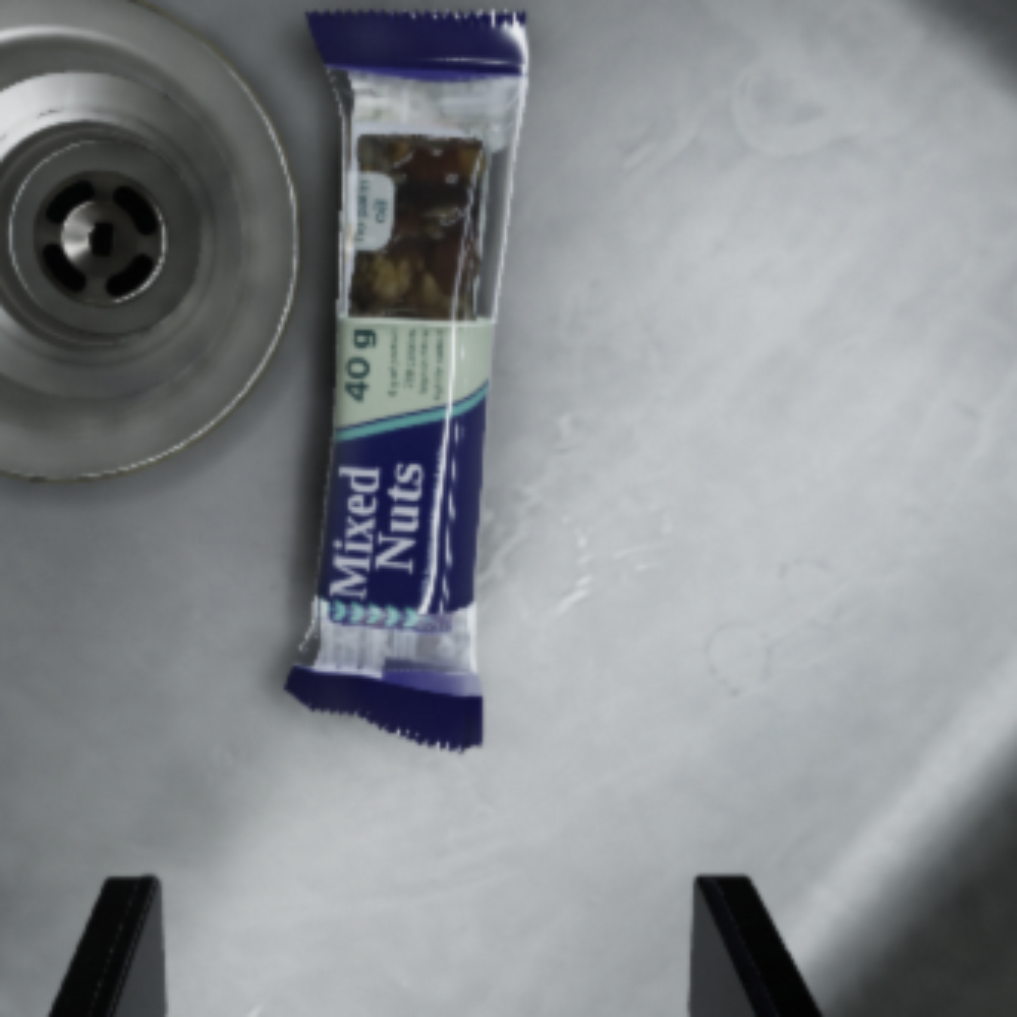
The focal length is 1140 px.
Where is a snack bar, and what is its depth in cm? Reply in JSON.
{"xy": [380, 542], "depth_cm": 25.0}
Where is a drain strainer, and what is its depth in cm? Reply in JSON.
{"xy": [77, 227], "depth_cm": 31.3}
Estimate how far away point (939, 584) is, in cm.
26.7
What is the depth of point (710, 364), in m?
0.26
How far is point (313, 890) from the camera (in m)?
0.28
